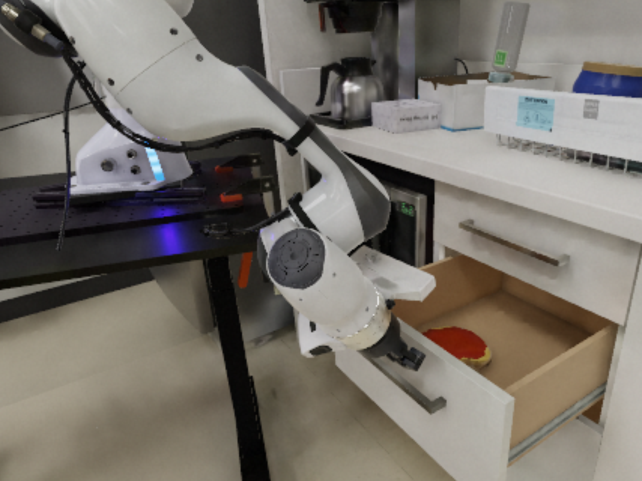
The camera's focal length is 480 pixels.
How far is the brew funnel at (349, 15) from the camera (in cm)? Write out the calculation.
True size: about 17.8 cm
Edge pixels: (318, 17), (381, 14)
Size in pixels = sqrt((381 - 318)^2 + (17 - 14)^2) = 63 px
Depth = focal length * true size / size in pixels = 480 * 17.8 / 63 = 135.6 cm
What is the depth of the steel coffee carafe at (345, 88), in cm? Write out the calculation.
True size: about 18.7 cm
Edge pixels: (320, 88), (383, 88)
Size in pixels = 383 - 320 = 63 px
Depth = focal length * true size / size in pixels = 480 * 18.7 / 63 = 142.5 cm
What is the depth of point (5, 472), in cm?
136.9
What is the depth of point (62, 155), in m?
2.050
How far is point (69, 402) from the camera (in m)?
1.630
